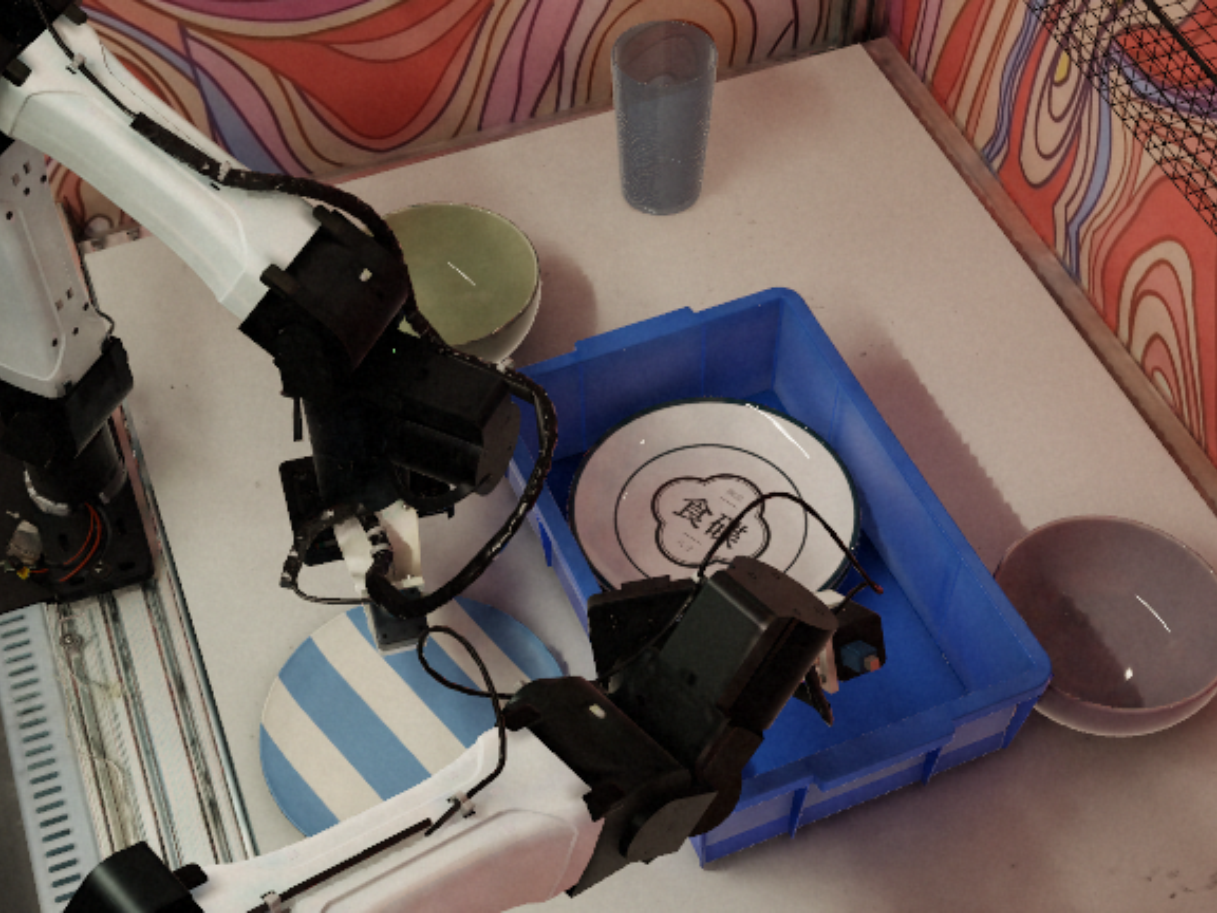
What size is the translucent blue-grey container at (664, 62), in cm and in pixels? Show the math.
Real size ≈ 15.4 cm
Edge pixels: (664, 21), (664, 215)
Apparent size = 215 - 21 = 194 px
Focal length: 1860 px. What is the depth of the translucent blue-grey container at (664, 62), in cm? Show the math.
Depth = focal length · real size / apparent size = 1860 · 15.4 / 194 = 147.6 cm
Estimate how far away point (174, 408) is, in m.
1.397
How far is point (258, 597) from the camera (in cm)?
128.6
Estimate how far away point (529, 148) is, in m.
1.570
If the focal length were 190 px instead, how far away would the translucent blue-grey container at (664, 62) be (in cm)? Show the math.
Depth = focal length · real size / apparent size = 190 · 15.4 / 194 = 15.1 cm
